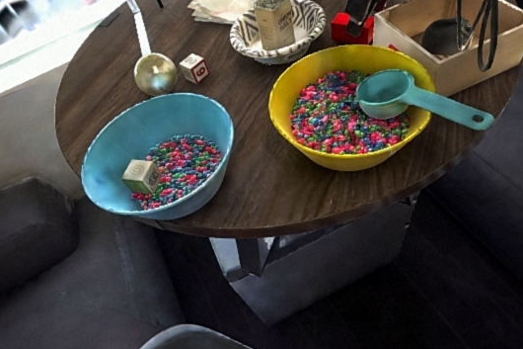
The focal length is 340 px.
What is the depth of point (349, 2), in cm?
42.1
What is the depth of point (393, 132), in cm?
37.1
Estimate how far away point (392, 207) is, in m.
0.912
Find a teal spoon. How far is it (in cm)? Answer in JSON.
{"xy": [377, 95], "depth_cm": 40.9}
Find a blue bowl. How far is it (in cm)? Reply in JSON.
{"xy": [155, 115], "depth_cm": 44.1}
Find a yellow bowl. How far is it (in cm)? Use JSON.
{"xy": [356, 54], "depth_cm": 42.1}
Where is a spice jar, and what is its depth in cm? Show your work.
Location: (278, 33)
Edge pixels: (256, 23), (292, 15)
Size in the image = √((292 − 256)² + (23 − 15)²) = 37 px
Actual size ≈ 5.4 cm
Depth = focal length × actual size / size in the image = 340 × 5.4 / 37 = 49.6 cm
